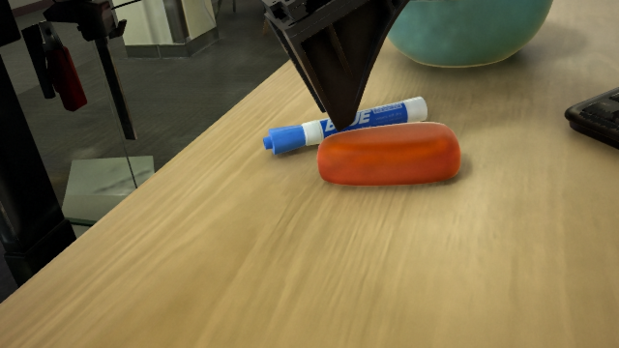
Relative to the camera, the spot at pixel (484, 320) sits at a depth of 22.4 cm.
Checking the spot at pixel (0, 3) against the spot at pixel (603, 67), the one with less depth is the spot at pixel (603, 67).
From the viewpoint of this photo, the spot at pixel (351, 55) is 34.1 cm away.
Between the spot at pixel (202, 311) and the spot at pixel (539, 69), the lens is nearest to the spot at pixel (202, 311).
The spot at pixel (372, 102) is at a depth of 45.2 cm.
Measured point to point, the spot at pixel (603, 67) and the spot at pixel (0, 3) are 57.8 cm apart.
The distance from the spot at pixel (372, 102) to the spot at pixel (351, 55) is 11.5 cm.
